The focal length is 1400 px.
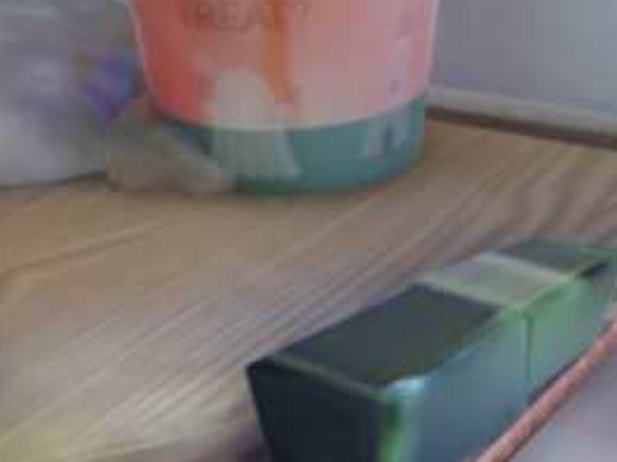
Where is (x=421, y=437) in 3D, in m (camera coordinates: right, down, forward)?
(0.033, 0.061, 0.413)

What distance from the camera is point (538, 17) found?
0.808 metres

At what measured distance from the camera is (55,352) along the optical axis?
1.693 feet

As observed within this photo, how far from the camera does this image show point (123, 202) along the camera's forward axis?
2.120 ft

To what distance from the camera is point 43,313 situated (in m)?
0.546

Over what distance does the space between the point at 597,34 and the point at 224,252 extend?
11.87 inches

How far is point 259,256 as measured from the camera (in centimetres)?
58.6

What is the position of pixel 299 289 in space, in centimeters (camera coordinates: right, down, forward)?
(-0.4, 2.3, 55.6)

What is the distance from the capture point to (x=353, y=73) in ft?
2.037

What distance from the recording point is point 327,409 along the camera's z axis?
41.0 cm

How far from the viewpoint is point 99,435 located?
46.2 cm
